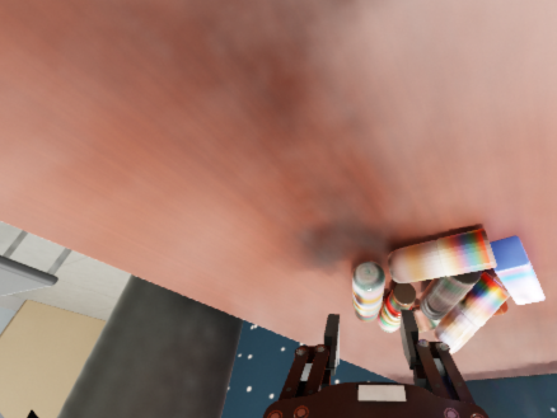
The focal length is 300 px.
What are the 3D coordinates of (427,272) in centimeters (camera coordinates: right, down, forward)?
(9.2, 3.6, 15.9)

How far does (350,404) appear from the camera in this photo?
0.129 meters

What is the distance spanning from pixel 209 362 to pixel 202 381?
15mm

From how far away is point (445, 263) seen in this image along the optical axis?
151 mm

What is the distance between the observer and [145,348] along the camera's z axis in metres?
0.318

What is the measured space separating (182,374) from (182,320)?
43mm

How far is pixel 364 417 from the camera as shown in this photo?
0.123 meters

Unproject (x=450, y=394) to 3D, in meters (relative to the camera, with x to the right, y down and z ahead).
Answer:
(0.091, 0.091, 0.140)

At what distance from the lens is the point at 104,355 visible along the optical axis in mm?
328

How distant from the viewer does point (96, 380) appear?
1.034 ft

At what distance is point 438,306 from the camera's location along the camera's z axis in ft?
0.647

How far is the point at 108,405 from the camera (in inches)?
11.75

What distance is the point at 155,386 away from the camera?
30.3 centimetres

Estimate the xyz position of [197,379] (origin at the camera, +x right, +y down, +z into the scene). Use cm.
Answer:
(-5.2, 14.5, 31.7)
